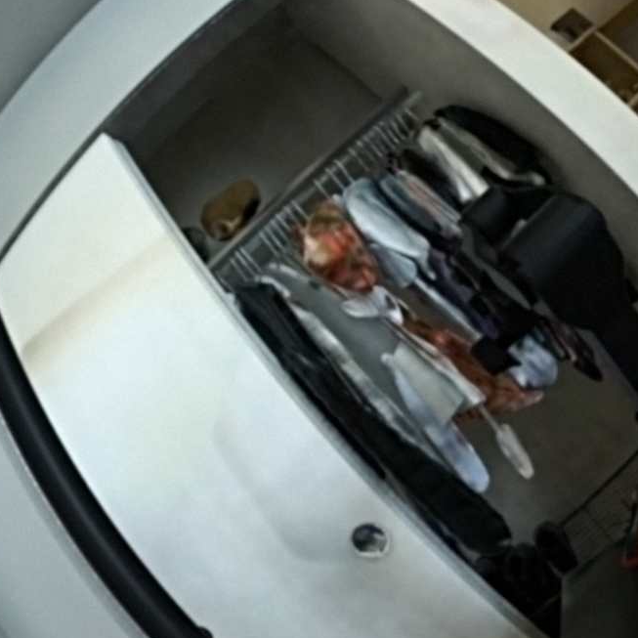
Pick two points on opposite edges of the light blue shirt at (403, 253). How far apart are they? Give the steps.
Real size ~ 11.2 cm
Opposite edges: (381, 270), (424, 238)
Size in the image = sqrt((424 - 381)**2 + (270 - 238)**2) = 54 px
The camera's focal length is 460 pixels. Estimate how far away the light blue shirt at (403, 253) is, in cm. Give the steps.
Distance from the camera = focal length * real size / size in the image = 460 * 11.2 / 54 = 95.4 cm
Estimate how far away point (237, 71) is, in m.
1.725
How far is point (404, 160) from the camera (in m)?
1.094
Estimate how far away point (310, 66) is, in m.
1.683
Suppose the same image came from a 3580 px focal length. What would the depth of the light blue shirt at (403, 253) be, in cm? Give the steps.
Distance from the camera = focal length * real size / size in the image = 3580 * 11.2 / 54 = 742.5 cm
